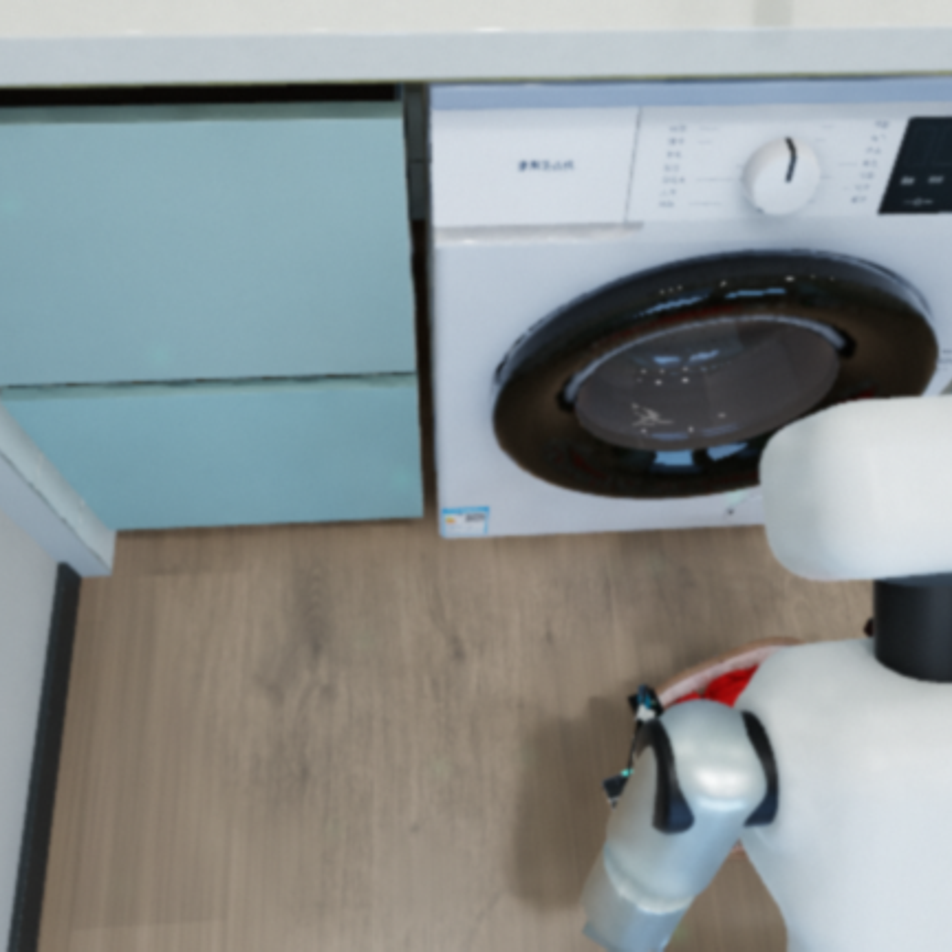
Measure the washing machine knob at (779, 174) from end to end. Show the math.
Real span ≈ 5.8 cm
Endpoints: (756, 151), (806, 201)
Span in the image = √((806 − 756)² + (201 − 151)²) = 71 px
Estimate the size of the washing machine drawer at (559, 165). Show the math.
Real span ≈ 15.9 cm
Endpoints: (432, 167), (629, 165)
Span in the image = √((629 − 432)² + (167 − 165)²) = 197 px
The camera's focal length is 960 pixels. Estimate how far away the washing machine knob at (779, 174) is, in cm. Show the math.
Distance from the camera = focal length × real span / span in the image = 960 × 5.8 / 71 = 78.4 cm
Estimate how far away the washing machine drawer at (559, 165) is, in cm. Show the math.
Distance from the camera = focal length × real span / span in the image = 960 × 15.9 / 197 = 77.5 cm
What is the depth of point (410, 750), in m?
1.334
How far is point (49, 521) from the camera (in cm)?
123.1
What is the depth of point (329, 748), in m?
1.331
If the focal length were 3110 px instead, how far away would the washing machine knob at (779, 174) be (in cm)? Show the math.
Distance from the camera = focal length × real span / span in the image = 3110 × 5.8 / 71 = 254.1 cm
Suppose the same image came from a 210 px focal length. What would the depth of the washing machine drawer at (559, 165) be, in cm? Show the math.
Distance from the camera = focal length × real span / span in the image = 210 × 15.9 / 197 = 16.9 cm
